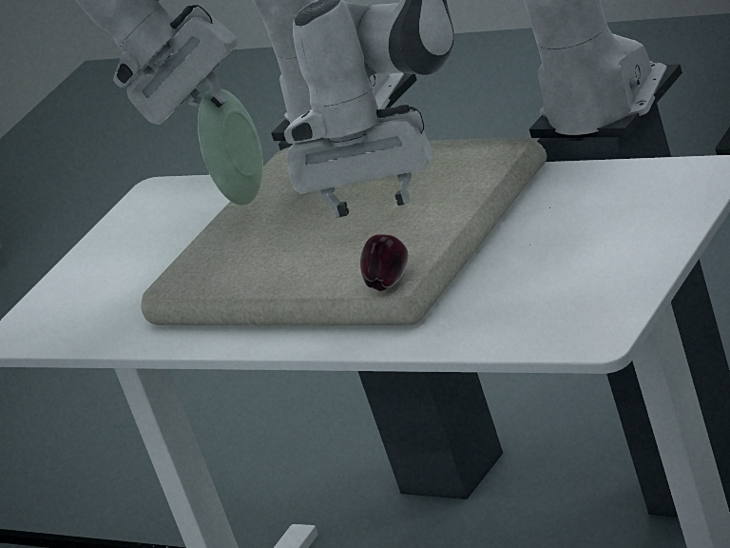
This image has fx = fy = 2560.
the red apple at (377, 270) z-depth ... 354 centimetres
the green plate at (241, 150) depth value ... 384 centimetres
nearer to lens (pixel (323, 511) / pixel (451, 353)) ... pixel (451, 353)
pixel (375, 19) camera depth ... 350 centimetres
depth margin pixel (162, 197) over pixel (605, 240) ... 58 centimetres
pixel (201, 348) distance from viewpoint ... 369 centimetres
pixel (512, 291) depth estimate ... 357 centimetres
